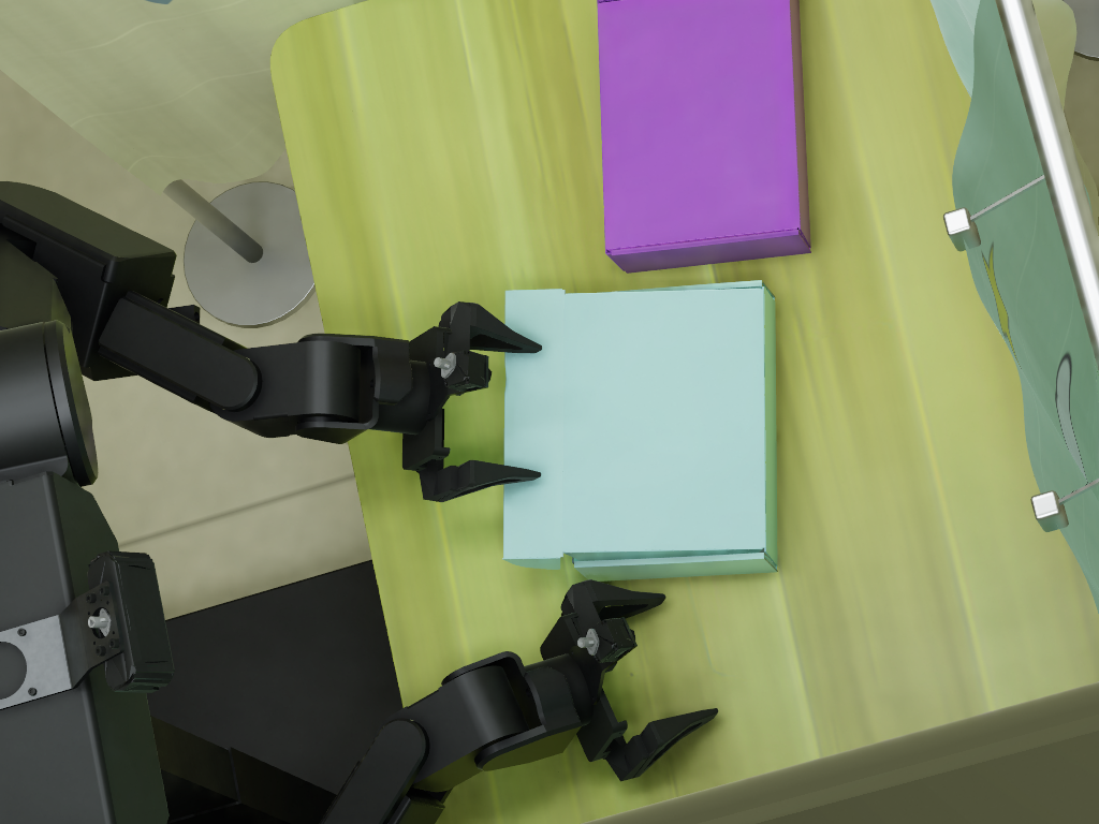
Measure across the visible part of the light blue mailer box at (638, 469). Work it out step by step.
Actual size ≈ 22.9 cm
Endpoints: (637, 289), (640, 579)
Size in pixels = √((640 − 637)² + (579 − 289)²) = 290 px
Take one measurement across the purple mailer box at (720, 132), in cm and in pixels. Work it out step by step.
Actual size ≈ 16.4 cm
Endpoints: (601, 137), (804, 130)
Size in pixels = √((804 − 601)² + (137 − 130)²) = 203 px
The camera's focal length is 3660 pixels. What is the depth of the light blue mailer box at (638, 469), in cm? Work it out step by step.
Depth = focal length × actual size ÷ size in pixels = 3660 × 22.9 ÷ 290 = 289.0 cm
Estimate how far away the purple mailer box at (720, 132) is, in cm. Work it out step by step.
Depth = focal length × actual size ÷ size in pixels = 3660 × 16.4 ÷ 203 = 295.7 cm
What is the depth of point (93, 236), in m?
2.869
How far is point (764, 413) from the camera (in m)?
2.853
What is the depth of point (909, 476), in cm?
286.2
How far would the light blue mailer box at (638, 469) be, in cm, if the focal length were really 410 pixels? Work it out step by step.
Depth = focal length × actual size ÷ size in pixels = 410 × 22.9 ÷ 290 = 32.4 cm
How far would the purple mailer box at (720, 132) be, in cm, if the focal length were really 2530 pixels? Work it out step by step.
Depth = focal length × actual size ÷ size in pixels = 2530 × 16.4 ÷ 203 = 204.4 cm
